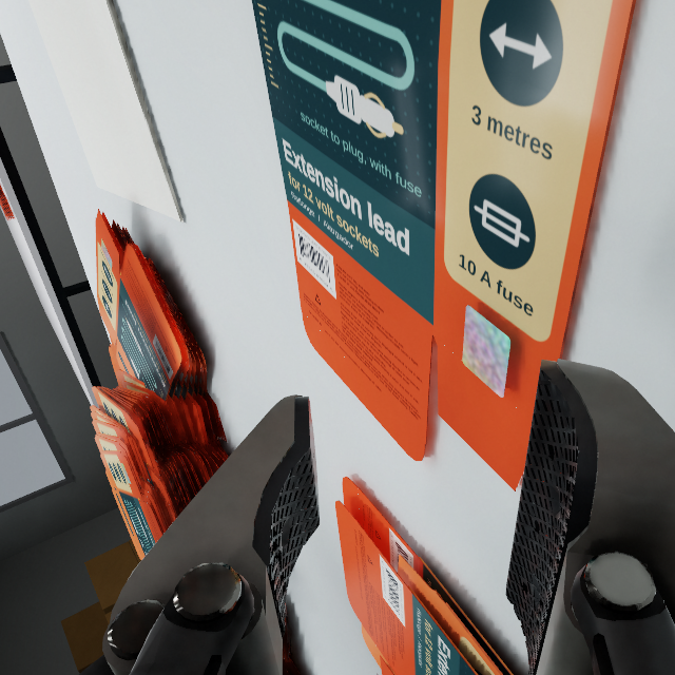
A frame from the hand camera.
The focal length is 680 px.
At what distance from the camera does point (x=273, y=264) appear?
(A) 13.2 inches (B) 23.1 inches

(A)

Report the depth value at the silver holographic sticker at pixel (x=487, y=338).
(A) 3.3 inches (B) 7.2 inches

(B)

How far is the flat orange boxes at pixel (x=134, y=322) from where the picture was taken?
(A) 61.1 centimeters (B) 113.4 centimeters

(A)

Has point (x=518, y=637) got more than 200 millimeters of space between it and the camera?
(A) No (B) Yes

(B)

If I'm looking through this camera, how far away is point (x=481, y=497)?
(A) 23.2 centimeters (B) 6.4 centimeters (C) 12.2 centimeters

(A)

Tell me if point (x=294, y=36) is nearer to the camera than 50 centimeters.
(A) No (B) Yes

(B)

